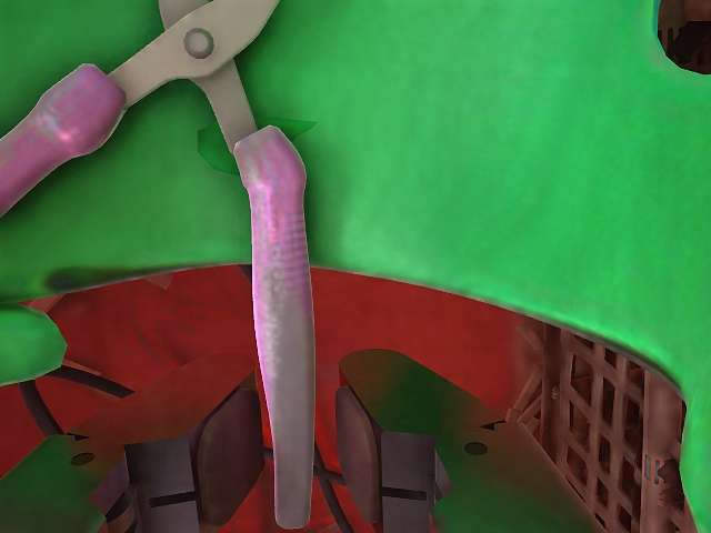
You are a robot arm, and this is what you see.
What's the depth to pixel x=710, y=410? No need to be exact.
10 cm.
Quick one: depth of the purple handled snips at x=28, y=153? No need to be exact.
14 cm.
Give the depth of pixel x=469, y=92 relative to the camera. No need to be exact.
16 cm.
Between pixel x=170, y=378 and pixel x=294, y=187, which is at greater depth?
Pixel x=170, y=378.
What distance is pixel x=169, y=476 from the camera at? No need to be exact.
15 cm.
